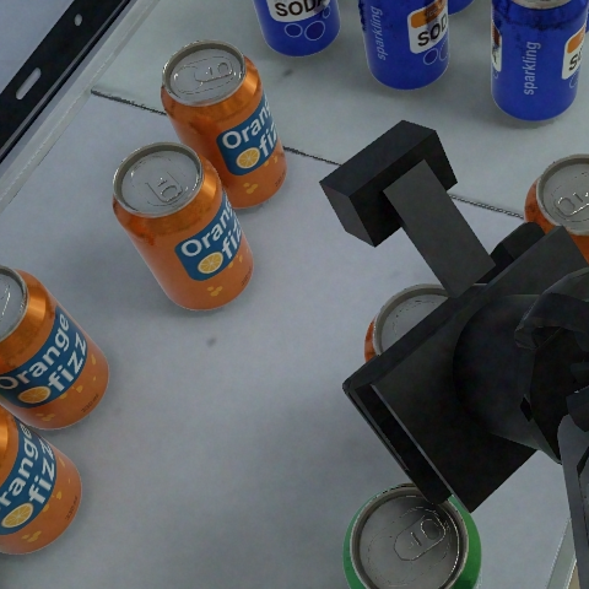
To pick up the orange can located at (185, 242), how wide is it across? 2.5 inches
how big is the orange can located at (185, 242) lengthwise 4.7 inches
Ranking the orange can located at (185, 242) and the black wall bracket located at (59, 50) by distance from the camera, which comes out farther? The black wall bracket
